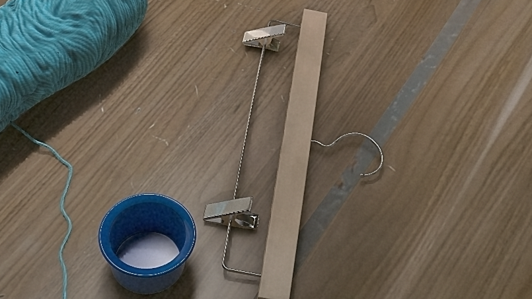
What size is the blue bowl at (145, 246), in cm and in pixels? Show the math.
Real span ~ 8.4 cm
Edges: (122, 286), (166, 196)
Apparent span = sqrt((166 - 122)**2 + (286 - 196)**2) = 100 px
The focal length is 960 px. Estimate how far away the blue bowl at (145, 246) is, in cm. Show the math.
Distance = focal length * real span / apparent span = 960 * 8.4 / 100 = 80.6 cm
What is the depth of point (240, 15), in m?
1.064
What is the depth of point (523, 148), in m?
0.970
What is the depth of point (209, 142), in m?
0.939
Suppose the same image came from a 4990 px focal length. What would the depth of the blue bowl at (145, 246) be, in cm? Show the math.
Distance = focal length * real span / apparent span = 4990 * 8.4 / 100 = 419.2 cm
